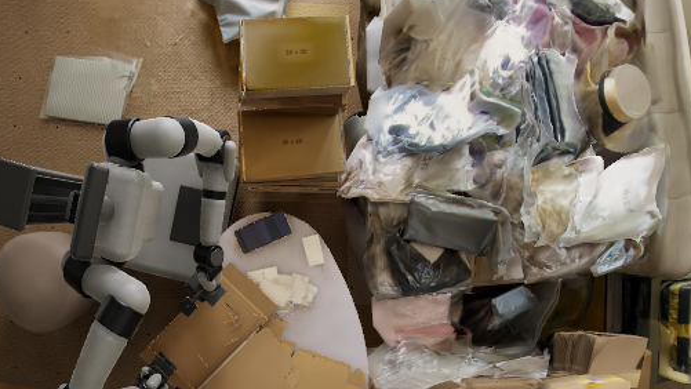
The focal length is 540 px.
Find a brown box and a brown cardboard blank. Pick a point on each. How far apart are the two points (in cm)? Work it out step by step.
Brown box: pixel (323, 53), depth ≈ 143.5 cm
Brown cardboard blank: pixel (233, 374), depth ≈ 139.9 cm
Gap across the image ≈ 94.7 cm
Depth gap = 143.5 − 139.9 = 3.6 cm
Total distance = √(gap across the image² + depth gap²) = √(94.7² + 3.6²) = 94.8 cm
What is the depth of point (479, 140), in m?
1.713
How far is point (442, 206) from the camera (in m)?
1.587
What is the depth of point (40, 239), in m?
1.580
